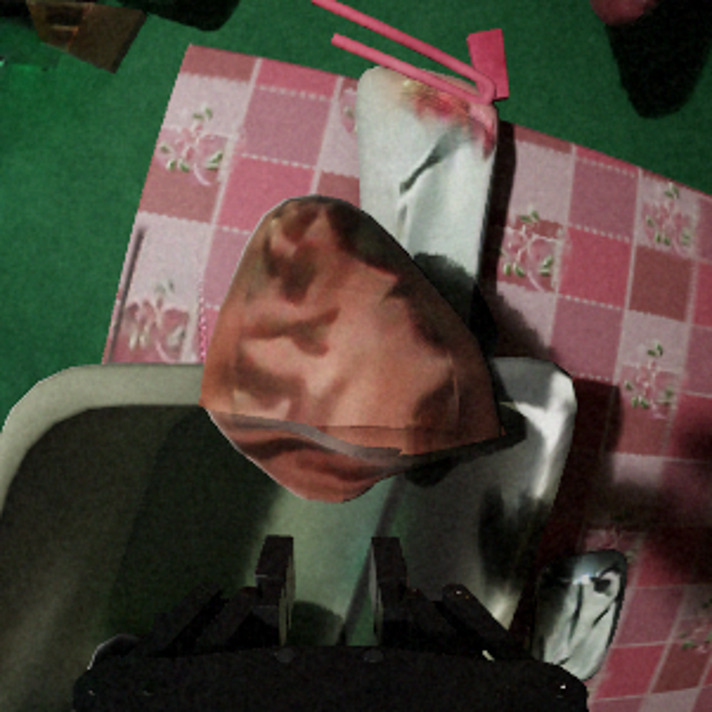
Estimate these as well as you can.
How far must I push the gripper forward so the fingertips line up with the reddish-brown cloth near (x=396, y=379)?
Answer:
I'd say 9.4 centimetres.
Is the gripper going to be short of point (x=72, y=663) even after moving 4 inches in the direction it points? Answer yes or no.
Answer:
Yes.
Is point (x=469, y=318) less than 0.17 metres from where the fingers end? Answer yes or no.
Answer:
No.
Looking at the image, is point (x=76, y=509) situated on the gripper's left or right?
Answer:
Easy: left.
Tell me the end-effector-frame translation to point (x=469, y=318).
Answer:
It's 11.2 centimetres right, 2.1 centimetres up and 34.7 centimetres forward.
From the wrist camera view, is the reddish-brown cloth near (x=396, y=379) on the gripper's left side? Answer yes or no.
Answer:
No.
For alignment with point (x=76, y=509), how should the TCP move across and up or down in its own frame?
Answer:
In the end effector's frame, pointing the fingers straight at point (x=76, y=509) calls for a shift of 16.8 centimetres left and 8.3 centimetres down.
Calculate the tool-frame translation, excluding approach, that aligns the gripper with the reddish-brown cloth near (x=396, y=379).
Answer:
Shift 2.5 centimetres right and 3.0 centimetres up.
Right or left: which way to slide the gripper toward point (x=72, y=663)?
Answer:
Going by the photo, left.
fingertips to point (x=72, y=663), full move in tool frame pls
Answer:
The hand-frame displacement from the fingertips to point (x=72, y=663) is 22.9 centimetres left, 26.7 centimetres down and 22.4 centimetres forward.
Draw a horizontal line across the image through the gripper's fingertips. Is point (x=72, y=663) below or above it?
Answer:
In the image, point (x=72, y=663) is below the gripper's fingertips.
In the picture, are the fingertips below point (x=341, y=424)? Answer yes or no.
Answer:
Yes.
